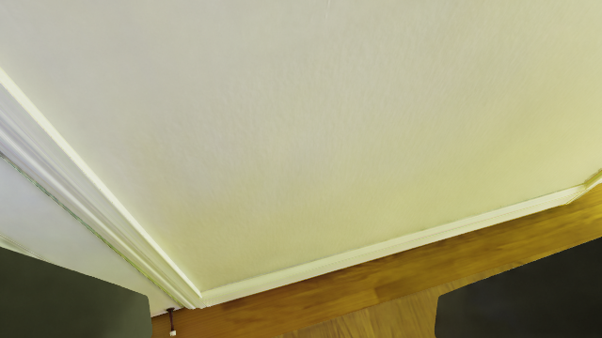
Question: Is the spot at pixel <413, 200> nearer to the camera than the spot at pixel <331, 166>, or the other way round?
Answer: The spot at pixel <331, 166>

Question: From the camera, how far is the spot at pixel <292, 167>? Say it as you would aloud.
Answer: Six hundred fifty-four millimetres

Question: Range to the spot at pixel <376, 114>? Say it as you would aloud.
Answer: Five hundred ninety-three millimetres

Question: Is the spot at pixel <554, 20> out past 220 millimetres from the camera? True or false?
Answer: True

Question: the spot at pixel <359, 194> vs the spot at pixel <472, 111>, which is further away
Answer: The spot at pixel <359, 194>

